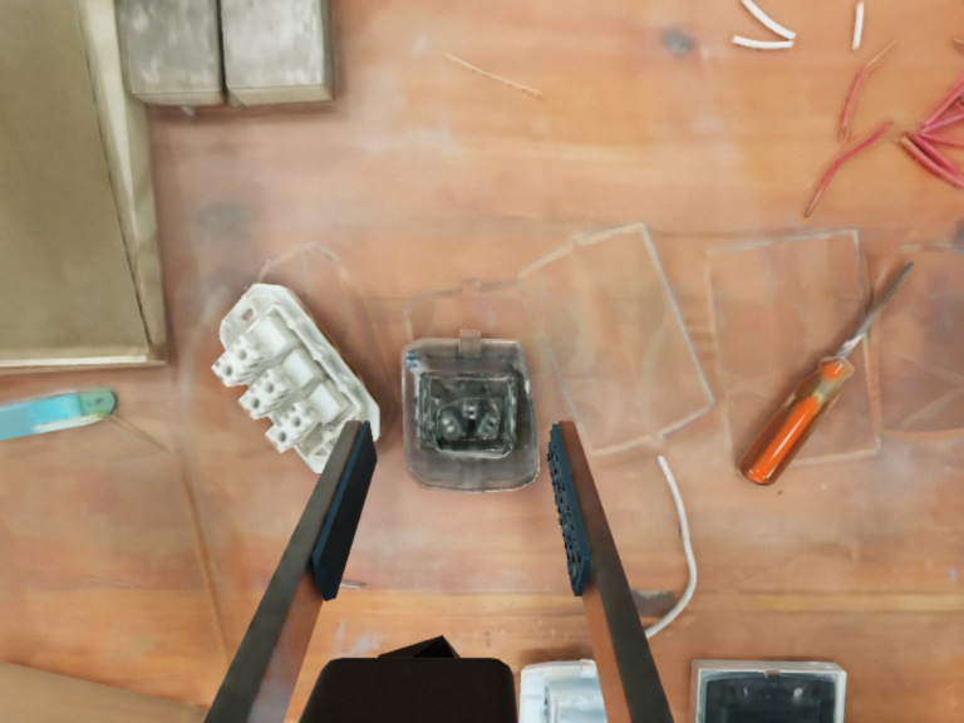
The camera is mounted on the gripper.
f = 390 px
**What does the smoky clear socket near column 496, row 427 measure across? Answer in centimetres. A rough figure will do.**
7 centimetres wide.

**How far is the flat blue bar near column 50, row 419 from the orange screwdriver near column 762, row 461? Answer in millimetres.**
Somewhere around 382 millimetres.

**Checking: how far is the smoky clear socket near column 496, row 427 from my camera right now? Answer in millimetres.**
190 millimetres, roughly.

